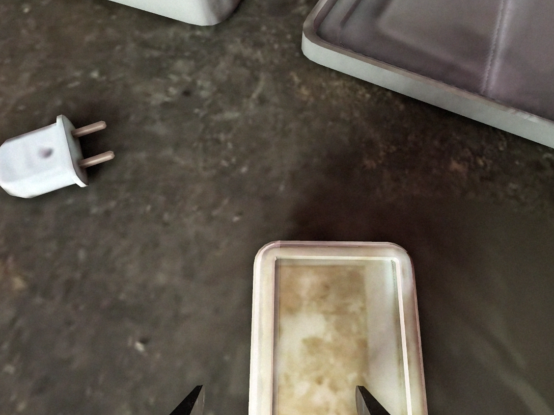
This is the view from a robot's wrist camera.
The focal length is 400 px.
**Identify the one closer to the camera: the white plug @ (51, 152) or the point at (399, 63).**
The white plug @ (51, 152).

**Quick one: depth of the point at (315, 305)? (in centimetres)**
14 cm.

**Estimate depth: the point at (356, 402). (in centimetres)**
13 cm.

**Which sits closer to the camera, the point at (348, 324) or the point at (186, 411), in this frame?**
The point at (186, 411).

**Estimate the real-world distance between the point at (399, 63) and the white plug @ (51, 152). (in centimetres)**
18 cm.

**Give me the range from the camera to the point at (516, 132). (in centimetres)**
20 cm.

**What depth would a depth sensor at the camera report for the point at (500, 76)? (in centimetres)**
21 cm.

